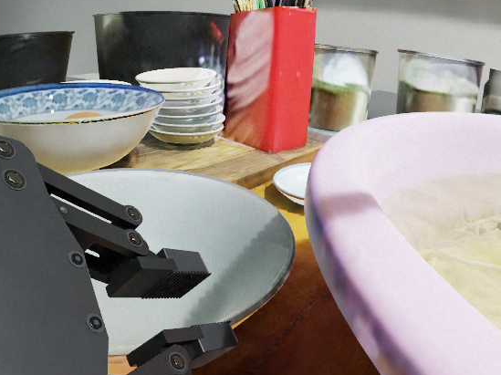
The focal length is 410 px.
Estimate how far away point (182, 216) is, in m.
0.260
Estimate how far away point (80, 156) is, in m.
0.322
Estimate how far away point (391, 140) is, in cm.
18.5
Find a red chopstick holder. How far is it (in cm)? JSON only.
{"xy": [248, 106], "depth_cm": 48.7}
